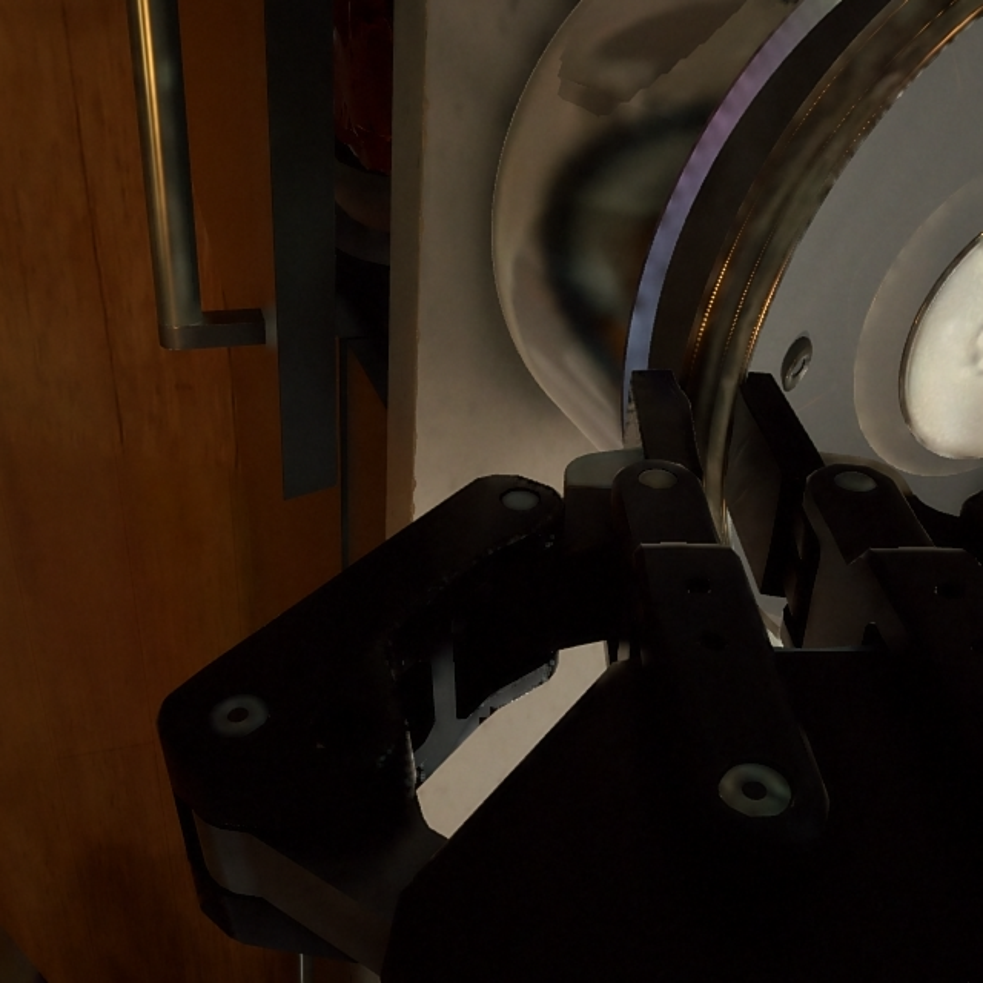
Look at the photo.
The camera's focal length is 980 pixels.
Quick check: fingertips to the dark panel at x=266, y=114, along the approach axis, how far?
Approx. 5.6 inches.
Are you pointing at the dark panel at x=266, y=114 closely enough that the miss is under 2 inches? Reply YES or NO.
NO.
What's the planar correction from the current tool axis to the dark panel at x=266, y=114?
Left: 4.1 inches and up: 1.2 inches.
